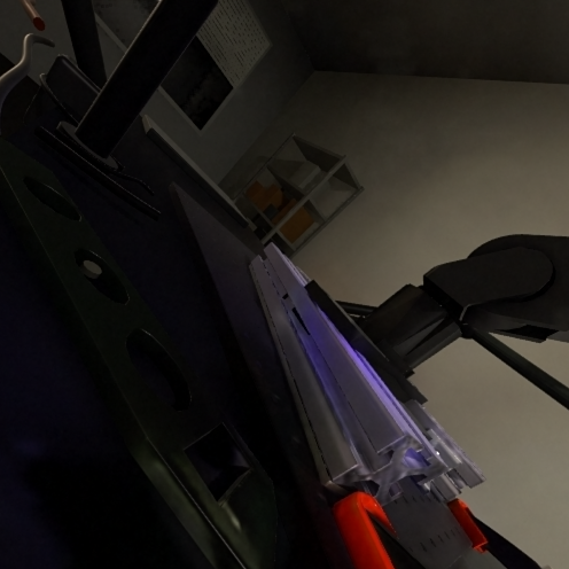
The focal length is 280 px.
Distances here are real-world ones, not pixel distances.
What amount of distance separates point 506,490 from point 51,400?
1.653m

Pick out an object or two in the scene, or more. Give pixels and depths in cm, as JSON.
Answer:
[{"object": "bracket", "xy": [231, 543], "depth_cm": 6.6}]

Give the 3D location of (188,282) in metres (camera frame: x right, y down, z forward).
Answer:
(-0.078, 0.003, 0.206)

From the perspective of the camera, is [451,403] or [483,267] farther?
[451,403]

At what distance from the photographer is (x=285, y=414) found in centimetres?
14.1

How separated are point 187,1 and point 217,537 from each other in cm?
30.2

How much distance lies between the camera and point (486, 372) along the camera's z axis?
142.5 centimetres

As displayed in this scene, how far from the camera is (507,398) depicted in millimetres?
1333

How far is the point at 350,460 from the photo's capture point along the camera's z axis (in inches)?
4.69

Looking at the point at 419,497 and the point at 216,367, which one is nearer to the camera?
the point at 216,367

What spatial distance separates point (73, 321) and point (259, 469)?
8.7 cm

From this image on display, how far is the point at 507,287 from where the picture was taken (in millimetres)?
224

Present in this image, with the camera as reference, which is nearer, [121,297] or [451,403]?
[121,297]

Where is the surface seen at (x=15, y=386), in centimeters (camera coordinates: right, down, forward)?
(-7.1, 2.7, 5.9)

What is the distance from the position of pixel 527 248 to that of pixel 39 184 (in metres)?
0.301

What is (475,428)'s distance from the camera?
4.336ft

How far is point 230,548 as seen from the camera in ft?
0.212

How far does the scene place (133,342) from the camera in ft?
0.347
